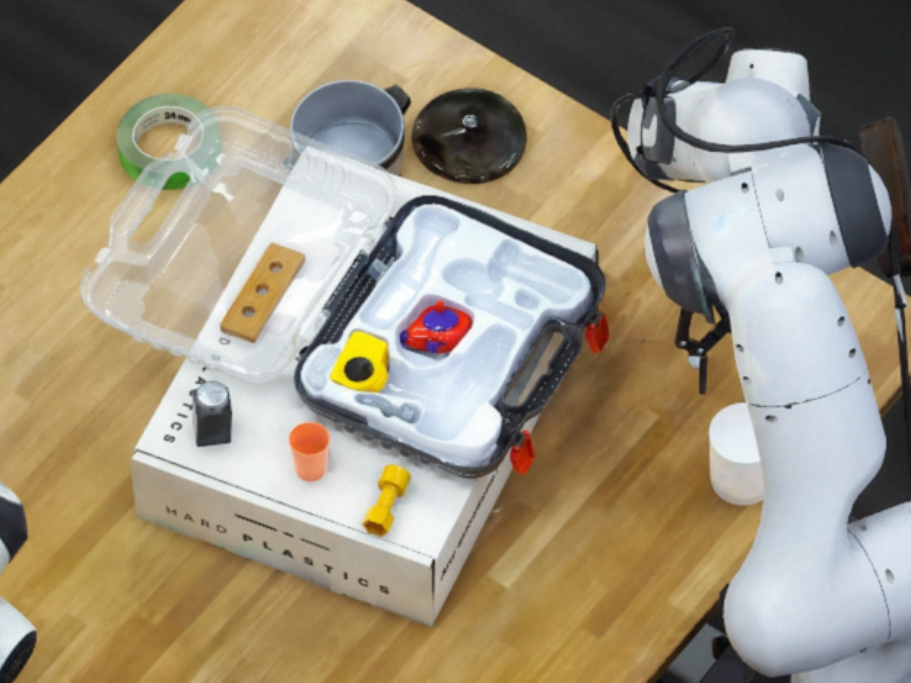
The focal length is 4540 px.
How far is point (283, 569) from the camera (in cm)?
451.4
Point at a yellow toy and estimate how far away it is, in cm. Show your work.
Position in the image: (368, 361)
Edges: (340, 353), (386, 374)
Span in pixels = √((386 - 340)² + (374 - 353)²) = 51 px
Actual span ≈ 5.2 cm
Distance = focal length × actual span / span in pixels = 4540 × 5.2 / 51 = 462.9 cm
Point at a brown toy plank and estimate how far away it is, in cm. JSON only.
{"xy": [262, 276], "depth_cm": 457.3}
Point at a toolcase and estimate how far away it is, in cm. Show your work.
Position in the image: (342, 202)
Edges: (125, 196), (560, 384)
Span in pixels = √((560 - 125)² + (384 - 196)²) = 474 px
Actual span ≈ 49.9 cm
Distance = focal length × actual span / span in pixels = 4540 × 49.9 / 474 = 477.9 cm
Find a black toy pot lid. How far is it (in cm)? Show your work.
Position in the image: (447, 134)
Edges: (412, 135), (526, 135)
Span in pixels = 526 - 412 = 114 px
Actual span ≈ 12.2 cm
Distance = focal length × actual span / span in pixels = 4540 × 12.2 / 114 = 485.9 cm
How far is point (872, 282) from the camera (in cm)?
472.5
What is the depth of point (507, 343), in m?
4.501
